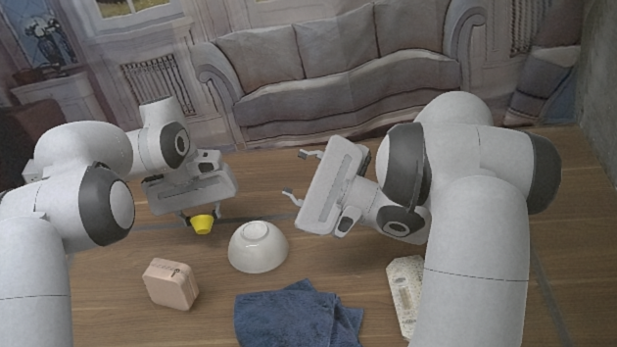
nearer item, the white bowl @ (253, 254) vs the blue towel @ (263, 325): blue towel
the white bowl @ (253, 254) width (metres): 0.14
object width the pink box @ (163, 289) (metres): 0.12
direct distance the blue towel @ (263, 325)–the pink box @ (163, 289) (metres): 0.25
